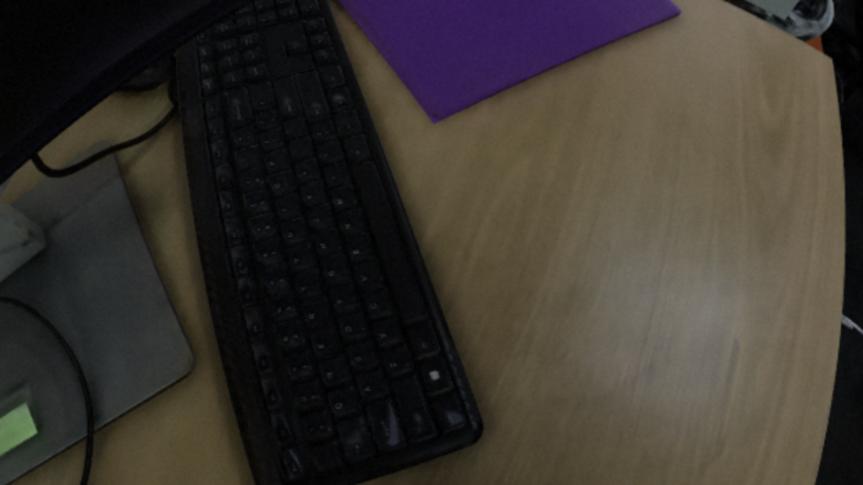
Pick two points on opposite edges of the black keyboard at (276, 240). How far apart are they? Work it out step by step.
True span ≈ 14.1 cm
Endpoints: (202, 267), (401, 196)
Apparent span = sqrt((401 - 202)^2 + (267 - 196)^2) = 211 px
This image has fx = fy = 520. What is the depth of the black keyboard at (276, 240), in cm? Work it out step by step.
Depth = focal length * true span / apparent span = 520 * 14.1 / 211 = 34.7 cm
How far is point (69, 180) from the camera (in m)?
0.365
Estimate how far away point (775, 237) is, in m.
0.356
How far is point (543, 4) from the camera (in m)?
0.425
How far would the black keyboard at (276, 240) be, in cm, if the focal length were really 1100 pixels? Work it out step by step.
Depth = focal length * true span / apparent span = 1100 * 14.1 / 211 = 73.5 cm
